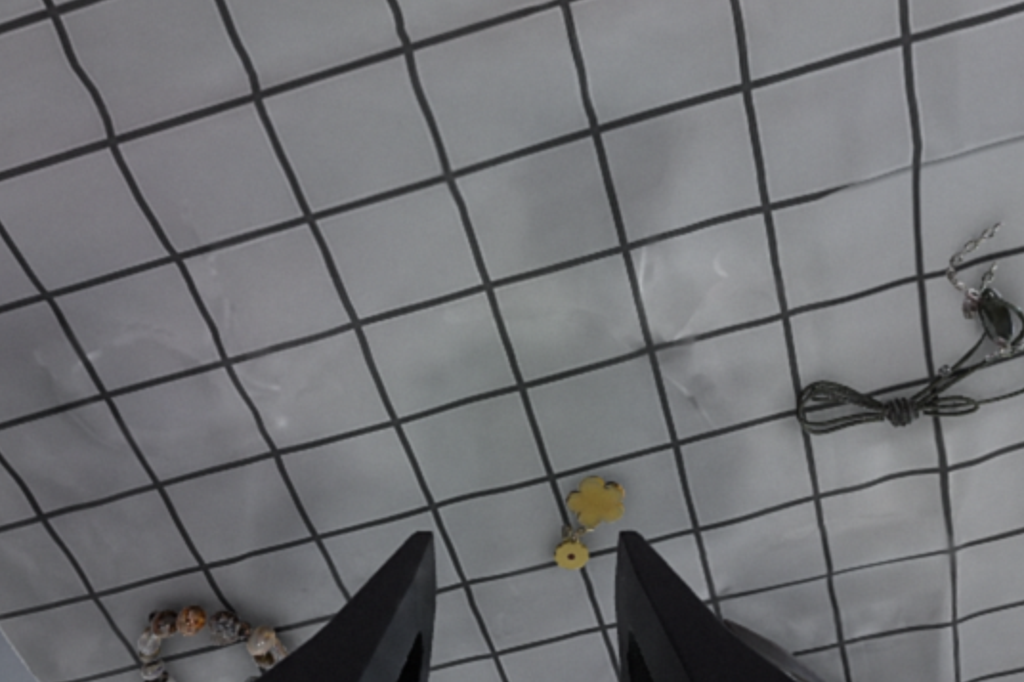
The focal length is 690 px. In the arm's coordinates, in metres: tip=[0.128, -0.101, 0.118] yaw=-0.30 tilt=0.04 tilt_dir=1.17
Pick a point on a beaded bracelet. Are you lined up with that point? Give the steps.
Beaded bracelet: at (195, 621)
Where the gripper would land: (526, 302)
Offset right in the image ≈ -0.126 m
Offset up in the image ≈ -0.129 m
Image right, in the arm's axes = (cos(yaw), sin(yaw)) = (cos(-0.30), sin(-0.30)) = (0.955, -0.296)
Image up, in the arm's axes = (-sin(yaw), cos(yaw)) = (0.296, 0.955)
Move = offset right * image right + offset up * image up = -0.126 * (0.955, -0.296) + (-0.129) * (0.296, 0.955) = (-0.159, -0.086) m
New position = tip + move = (0.128, -0.101) + (-0.159, -0.086) = (-0.031, -0.187) m
Length of the move = sqrt((-0.159)^2 + (-0.086)^2) = 0.181 m
Lined up (within 0.02 m)? 0.181 >= 0.02, so no
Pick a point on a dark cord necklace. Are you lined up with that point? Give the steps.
Dark cord necklace: at (975, 302)
Where the gripper would land: (526, 302)
Offset right in the image ≈ 0.151 m
Offset up in the image ≈ 0.002 m
Image right, in the arm's axes = (cos(yaw), sin(yaw)) = (cos(-0.30), sin(-0.30)) = (0.955, -0.296)
Image up, in the arm's axes = (-sin(yaw), cos(yaw)) = (0.296, 0.955)
Move = offset right * image right + offset up * image up = 0.151 * (0.955, -0.296) + 0.002 * (0.296, 0.955) = (0.145, -0.043) m
New position = tip + move = (0.128, -0.101) + (0.145, -0.043) = (0.273, -0.144) m
Length of the move = sqrt(0.145^2 + (-0.043)^2) = 0.151 m
Lined up (within 0.02 m)? 0.151 >= 0.02, so no
